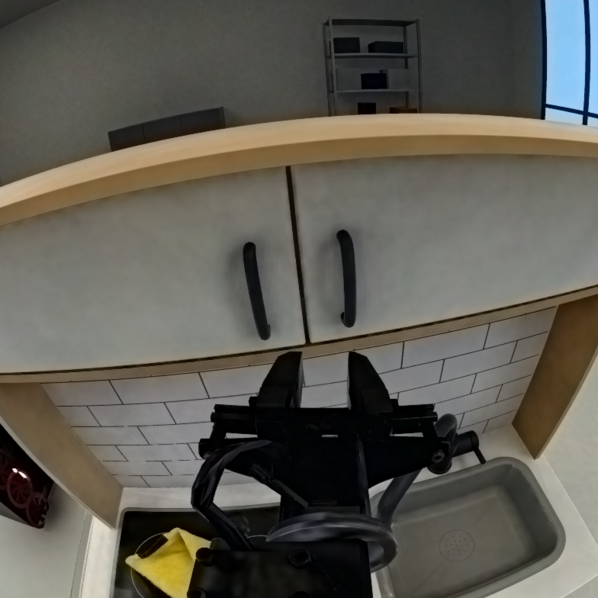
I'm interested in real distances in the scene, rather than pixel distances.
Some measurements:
Between point 155,436 and point 541,207, what's the distance?

441 millimetres.

What is the depth value of point 86,413?

350 millimetres.

In terms of distance from the camera, does point 458,234 exceed point 503,560? Return a boolean.

False

At what distance from the camera does point 541,207 appear?

201 millimetres.

Find which of point 506,223 and point 447,352 lies farther from the camera.

Point 447,352.

